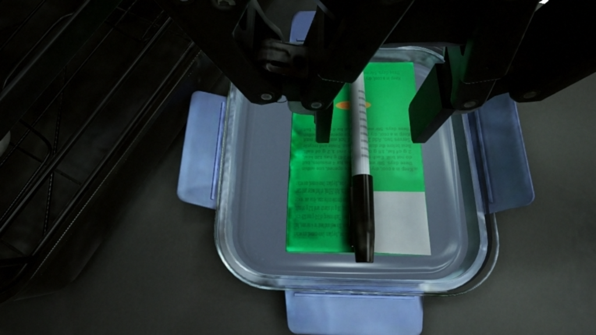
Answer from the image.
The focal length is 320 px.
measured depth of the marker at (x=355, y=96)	207 mm
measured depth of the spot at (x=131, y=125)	191 mm
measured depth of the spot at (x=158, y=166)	232 mm
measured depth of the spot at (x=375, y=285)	188 mm
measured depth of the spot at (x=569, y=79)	106 mm
